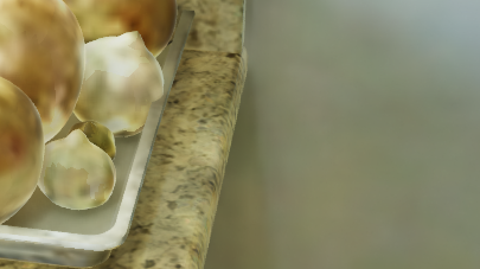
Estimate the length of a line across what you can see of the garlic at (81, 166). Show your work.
True size ≈ 4.4 cm
Opposite edges: (49, 199), (100, 148)
Apparent size = √((100 − 49)² + (199 − 148)²) = 72 px
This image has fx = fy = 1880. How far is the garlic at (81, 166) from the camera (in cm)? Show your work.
Depth = focal length × true size / apparent size = 1880 × 4.4 / 72 = 114.9 cm
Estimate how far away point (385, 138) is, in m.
1.365
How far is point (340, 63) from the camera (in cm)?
133.7
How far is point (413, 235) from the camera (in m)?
1.409
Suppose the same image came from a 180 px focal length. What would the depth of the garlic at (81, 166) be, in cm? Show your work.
Depth = focal length × true size / apparent size = 180 × 4.4 / 72 = 11.0 cm
